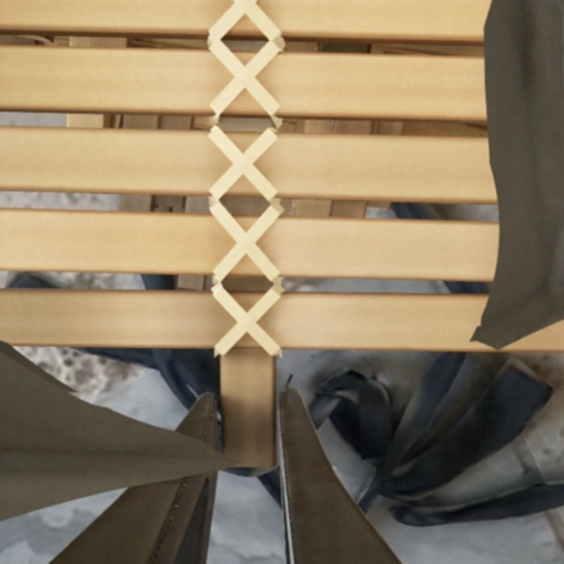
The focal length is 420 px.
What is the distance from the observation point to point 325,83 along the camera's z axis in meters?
0.093

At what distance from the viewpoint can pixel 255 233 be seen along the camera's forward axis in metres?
0.096

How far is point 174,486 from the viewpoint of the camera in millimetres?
70

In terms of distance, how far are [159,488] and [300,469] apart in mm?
24

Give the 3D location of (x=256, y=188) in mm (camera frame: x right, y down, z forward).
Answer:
(-6, -21, 95)

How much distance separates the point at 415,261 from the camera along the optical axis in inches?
3.84

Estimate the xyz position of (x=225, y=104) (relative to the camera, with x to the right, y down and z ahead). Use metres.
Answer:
(-0.013, -0.039, 0.093)

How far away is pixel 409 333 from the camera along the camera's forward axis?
10.0 cm

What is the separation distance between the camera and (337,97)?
0.093 meters

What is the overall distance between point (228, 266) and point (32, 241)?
0.046m

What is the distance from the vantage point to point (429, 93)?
93mm

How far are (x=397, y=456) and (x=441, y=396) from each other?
40 mm

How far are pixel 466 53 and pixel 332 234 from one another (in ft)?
0.287

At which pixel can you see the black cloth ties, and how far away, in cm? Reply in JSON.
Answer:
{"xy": [526, 398], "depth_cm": 21.8}

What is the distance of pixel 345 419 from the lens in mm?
230
